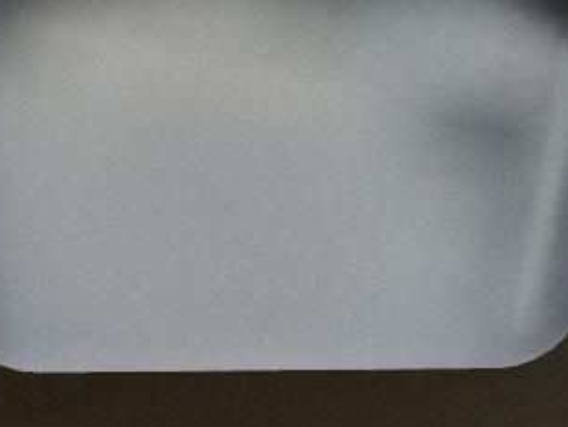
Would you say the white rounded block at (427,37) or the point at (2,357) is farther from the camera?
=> point at (2,357)
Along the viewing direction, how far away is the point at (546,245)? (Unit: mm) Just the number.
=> 119
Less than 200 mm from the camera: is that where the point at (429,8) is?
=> Yes.
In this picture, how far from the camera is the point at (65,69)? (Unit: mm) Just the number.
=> 107
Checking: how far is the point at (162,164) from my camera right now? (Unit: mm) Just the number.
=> 113
